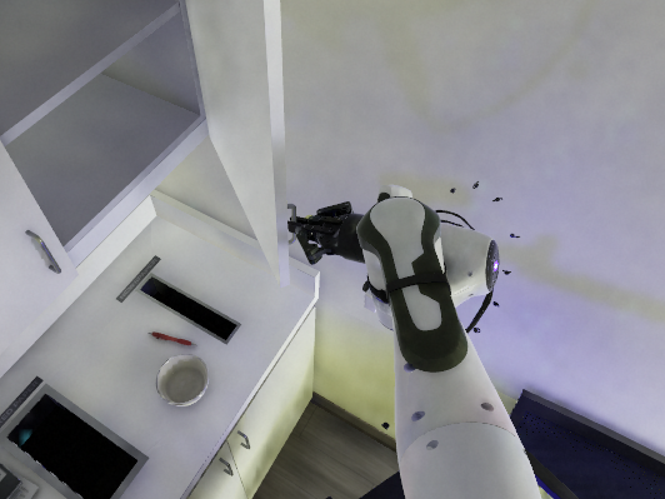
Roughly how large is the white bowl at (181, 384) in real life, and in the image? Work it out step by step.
True span ≈ 13.2 cm
Opposite edges: (182, 354), (182, 406)
Span in the image = 406 − 354 = 52 px
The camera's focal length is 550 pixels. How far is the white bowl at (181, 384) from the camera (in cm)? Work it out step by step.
Depth = focal length × true span / span in the image = 550 × 13.2 / 52 = 139.6 cm
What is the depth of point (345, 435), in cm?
214.2
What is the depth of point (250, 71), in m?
0.714
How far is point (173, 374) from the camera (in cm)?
140.0
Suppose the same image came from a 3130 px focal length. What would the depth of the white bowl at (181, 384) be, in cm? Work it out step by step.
Depth = focal length × true span / span in the image = 3130 × 13.2 / 52 = 794.5 cm
